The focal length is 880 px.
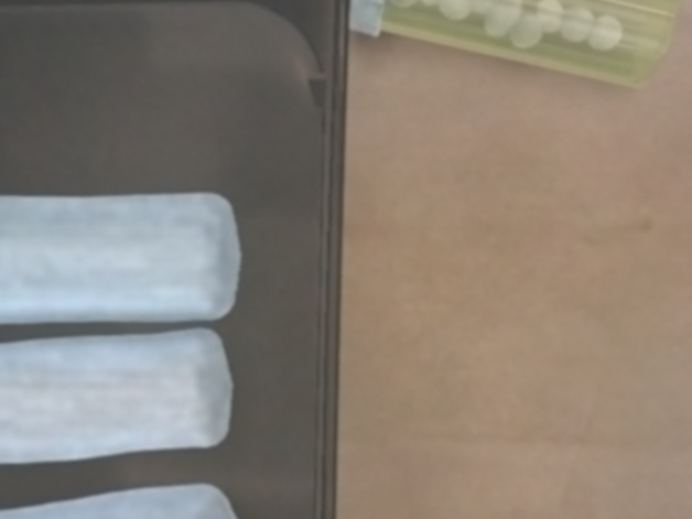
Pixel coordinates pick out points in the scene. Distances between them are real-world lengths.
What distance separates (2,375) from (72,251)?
2.9 cm

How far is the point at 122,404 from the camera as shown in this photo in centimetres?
17.0

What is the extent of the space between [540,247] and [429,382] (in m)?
0.038

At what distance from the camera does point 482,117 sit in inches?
7.91

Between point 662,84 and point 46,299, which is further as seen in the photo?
point 662,84

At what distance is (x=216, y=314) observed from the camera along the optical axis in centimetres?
18.1

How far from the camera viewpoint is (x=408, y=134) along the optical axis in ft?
0.660

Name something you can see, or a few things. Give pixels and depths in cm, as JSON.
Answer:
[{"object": "white bandage roll", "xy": [33, 272], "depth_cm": 17.4}]

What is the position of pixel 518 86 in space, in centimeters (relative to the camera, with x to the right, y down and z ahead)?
(3.8, -3.8, 20.1)

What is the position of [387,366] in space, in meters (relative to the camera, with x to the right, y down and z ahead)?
(0.009, 0.024, 0.197)

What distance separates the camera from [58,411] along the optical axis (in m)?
0.170

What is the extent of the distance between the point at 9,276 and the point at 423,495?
0.100m

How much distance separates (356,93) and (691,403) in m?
0.100

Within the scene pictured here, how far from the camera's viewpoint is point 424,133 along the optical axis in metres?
0.201

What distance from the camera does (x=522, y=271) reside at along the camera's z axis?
0.648 feet

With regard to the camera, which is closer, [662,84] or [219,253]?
[219,253]

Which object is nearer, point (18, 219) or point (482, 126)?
point (18, 219)

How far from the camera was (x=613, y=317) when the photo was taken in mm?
196
